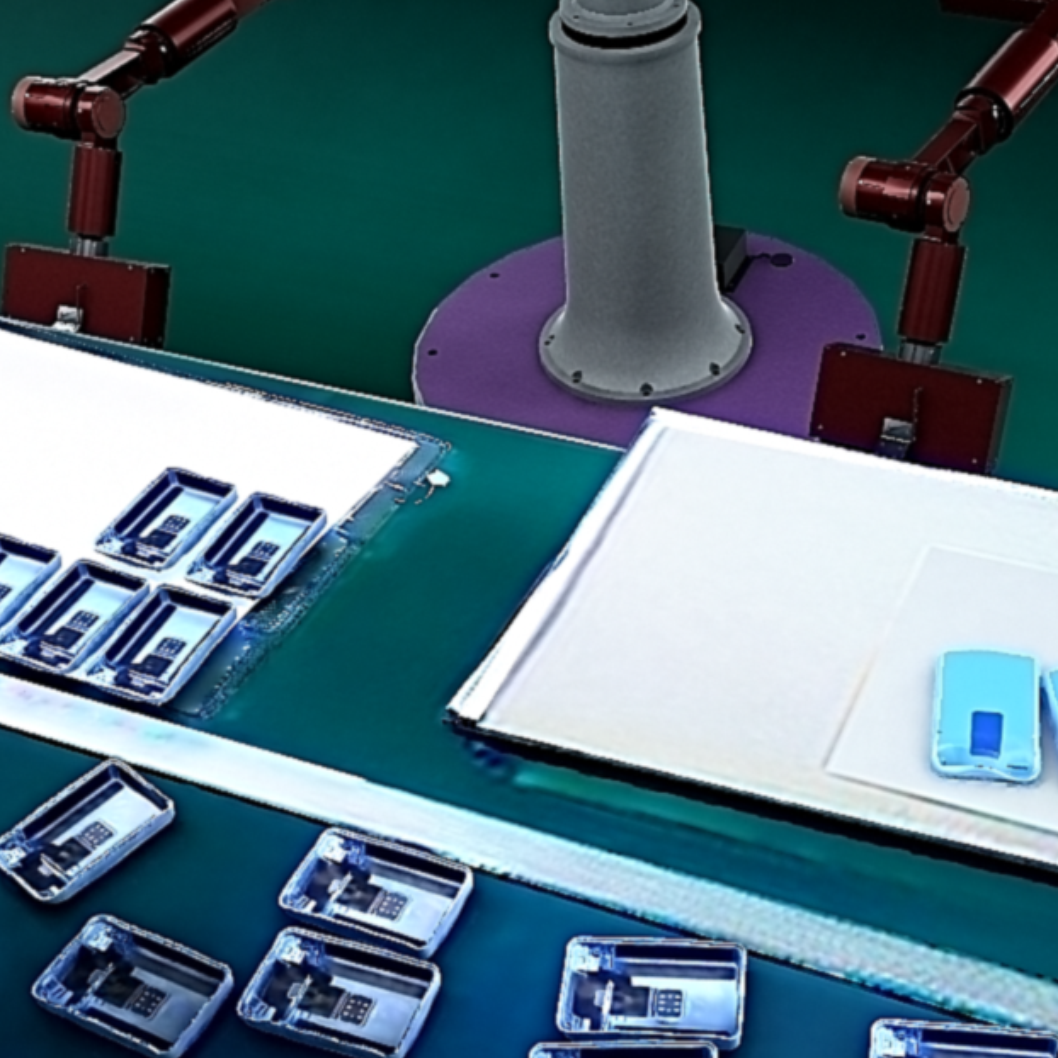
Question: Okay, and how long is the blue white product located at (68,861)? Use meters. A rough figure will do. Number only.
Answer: 0.1

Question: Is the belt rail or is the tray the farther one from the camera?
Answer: tray

